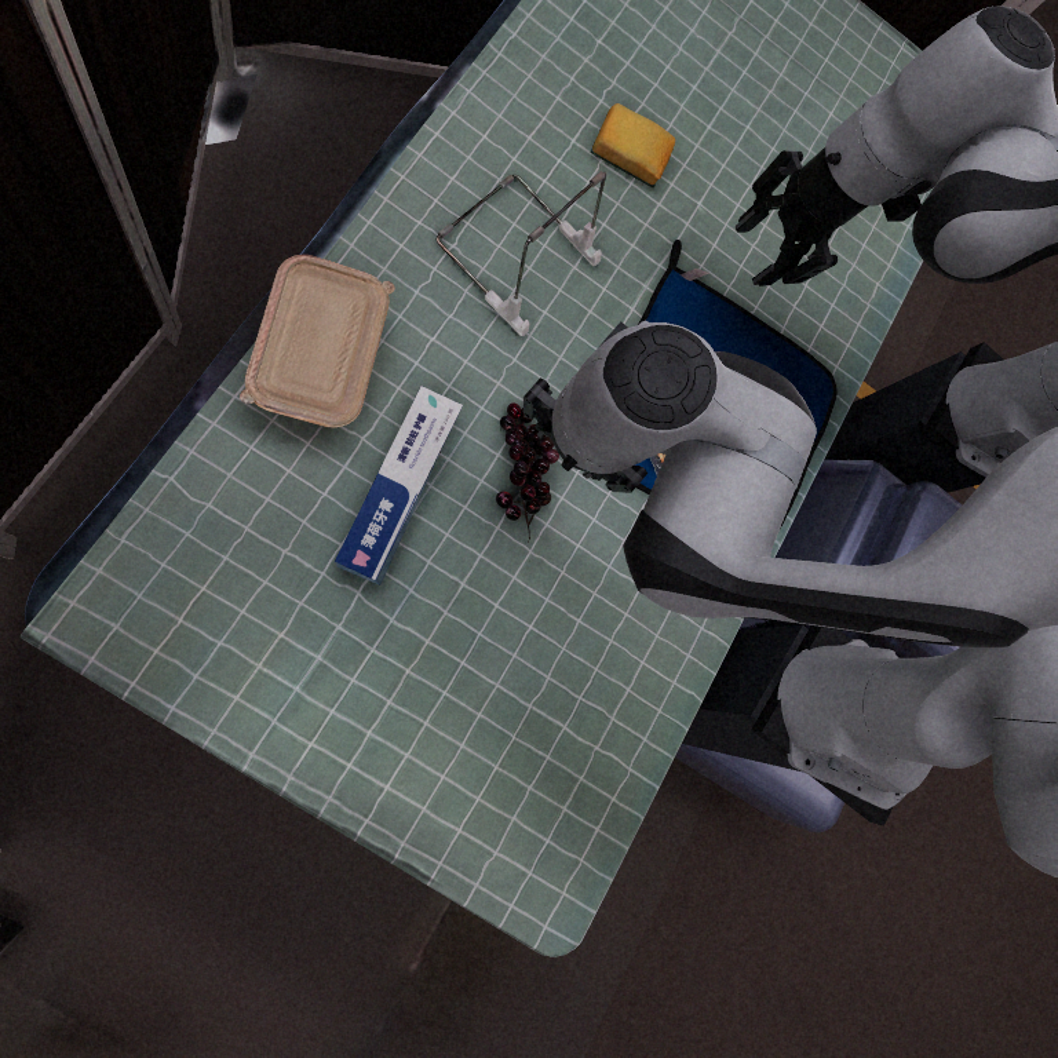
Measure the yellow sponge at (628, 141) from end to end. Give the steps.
Physical size ≈ 10.1 cm
Opposite edges: (600, 127), (668, 162)
Size in the image = √((668 - 600)² + (162 - 127)²) = 76 px
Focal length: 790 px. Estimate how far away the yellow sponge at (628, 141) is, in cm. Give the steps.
Depth = focal length · physical size / size in the image = 790 · 10.1 / 76 = 105.0 cm
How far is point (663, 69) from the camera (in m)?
1.114
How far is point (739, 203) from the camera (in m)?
1.111
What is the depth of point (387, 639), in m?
0.894
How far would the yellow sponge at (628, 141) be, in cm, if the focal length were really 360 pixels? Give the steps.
Depth = focal length · physical size / size in the image = 360 · 10.1 / 76 = 47.8 cm
